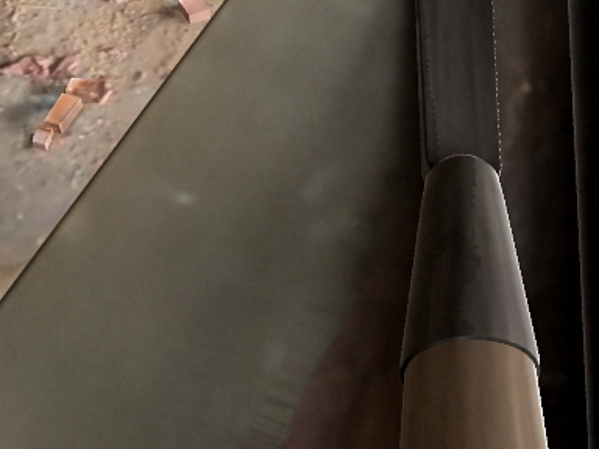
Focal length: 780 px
farther from lens, the surface at (312, 98) or the surface at (127, 247): The surface at (312, 98)
nearer the camera, the surface at (120, 172) or the surface at (492, 214): The surface at (492, 214)
the surface at (420, 343) vs the surface at (261, 325) closest: The surface at (420, 343)
the surface at (347, 398) depth estimate: 0.154 m
distance the surface at (127, 247) to the surface at (420, 343): 0.069 m
